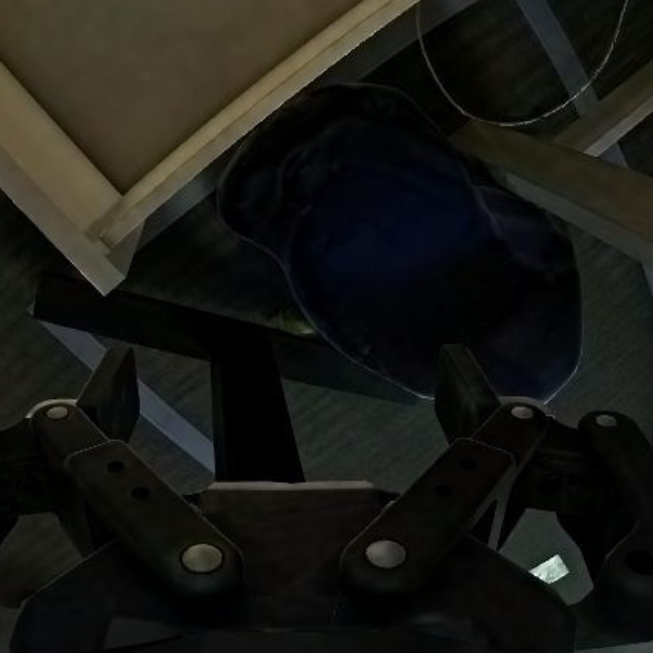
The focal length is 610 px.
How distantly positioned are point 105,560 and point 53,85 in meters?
0.406

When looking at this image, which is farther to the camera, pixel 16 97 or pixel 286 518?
pixel 16 97

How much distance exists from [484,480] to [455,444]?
1.1 cm

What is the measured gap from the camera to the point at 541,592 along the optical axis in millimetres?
82

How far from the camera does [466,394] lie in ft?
0.471

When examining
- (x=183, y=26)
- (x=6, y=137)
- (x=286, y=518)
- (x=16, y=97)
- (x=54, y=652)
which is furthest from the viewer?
(x=183, y=26)

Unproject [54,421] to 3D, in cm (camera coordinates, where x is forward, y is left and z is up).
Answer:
(11.6, 5.6, -2.0)

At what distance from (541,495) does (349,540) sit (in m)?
0.054

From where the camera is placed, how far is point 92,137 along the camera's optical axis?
0.411 metres

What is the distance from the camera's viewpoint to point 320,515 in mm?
98

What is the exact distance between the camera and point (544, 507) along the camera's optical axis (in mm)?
126

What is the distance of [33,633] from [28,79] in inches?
16.68

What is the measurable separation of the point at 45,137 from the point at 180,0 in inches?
5.42

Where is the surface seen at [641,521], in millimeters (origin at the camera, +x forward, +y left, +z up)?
(91, -54, -34)

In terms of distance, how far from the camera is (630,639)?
0.078 meters

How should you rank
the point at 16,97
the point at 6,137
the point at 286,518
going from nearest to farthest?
the point at 286,518 → the point at 6,137 → the point at 16,97

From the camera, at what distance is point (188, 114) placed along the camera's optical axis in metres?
0.418

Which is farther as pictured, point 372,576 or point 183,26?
point 183,26

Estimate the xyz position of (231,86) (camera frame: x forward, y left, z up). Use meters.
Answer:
(0.416, 0.068, 0.175)

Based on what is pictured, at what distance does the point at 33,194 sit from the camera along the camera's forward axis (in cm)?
30.7

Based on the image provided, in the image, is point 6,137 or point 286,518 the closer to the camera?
point 286,518

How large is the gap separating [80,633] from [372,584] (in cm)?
4.0

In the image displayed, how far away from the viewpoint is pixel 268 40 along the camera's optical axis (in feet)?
1.331
